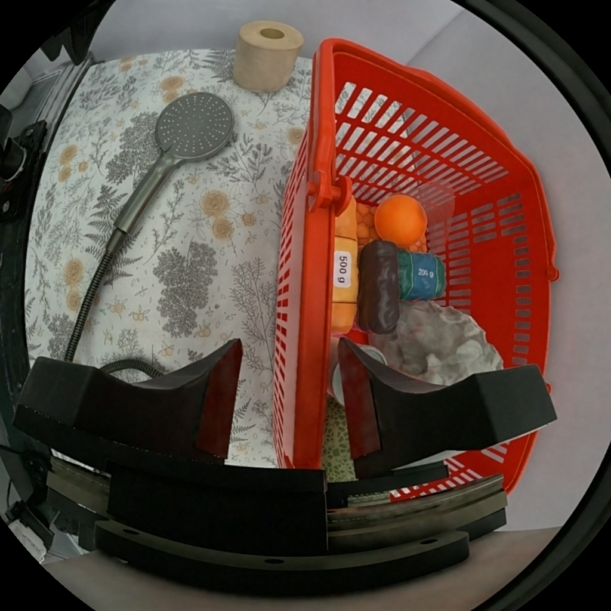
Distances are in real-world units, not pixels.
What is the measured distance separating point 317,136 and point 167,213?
284 millimetres

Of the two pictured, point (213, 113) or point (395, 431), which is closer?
point (395, 431)

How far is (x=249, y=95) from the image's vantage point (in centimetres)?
33.4

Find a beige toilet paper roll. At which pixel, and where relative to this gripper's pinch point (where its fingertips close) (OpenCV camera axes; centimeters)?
(263, 67), offset (-5.8, -39.4, 13.4)

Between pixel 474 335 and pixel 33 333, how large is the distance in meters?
0.606

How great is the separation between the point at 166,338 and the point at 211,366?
0.261 metres

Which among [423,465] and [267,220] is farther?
[267,220]

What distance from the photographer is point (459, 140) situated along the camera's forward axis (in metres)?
0.203

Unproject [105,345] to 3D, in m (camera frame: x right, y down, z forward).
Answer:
(-0.279, 0.056, 0.279)

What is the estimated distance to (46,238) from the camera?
240 millimetres

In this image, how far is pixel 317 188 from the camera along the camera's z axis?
0.347 ft

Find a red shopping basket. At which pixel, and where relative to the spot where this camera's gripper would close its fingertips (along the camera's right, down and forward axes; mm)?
(312, 233), offset (11, -52, -25)

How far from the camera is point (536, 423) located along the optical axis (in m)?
0.028

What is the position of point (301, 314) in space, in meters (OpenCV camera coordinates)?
(-0.002, 0.004, 0.117)

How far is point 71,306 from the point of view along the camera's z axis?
26.0 centimetres

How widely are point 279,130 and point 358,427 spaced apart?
1.403ft

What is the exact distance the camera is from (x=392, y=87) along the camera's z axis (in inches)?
6.04

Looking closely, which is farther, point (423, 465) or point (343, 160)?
point (343, 160)

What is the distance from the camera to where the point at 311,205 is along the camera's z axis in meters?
0.112

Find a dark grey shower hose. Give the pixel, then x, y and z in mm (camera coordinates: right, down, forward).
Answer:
(73, 341), at (-300, 47, 232)
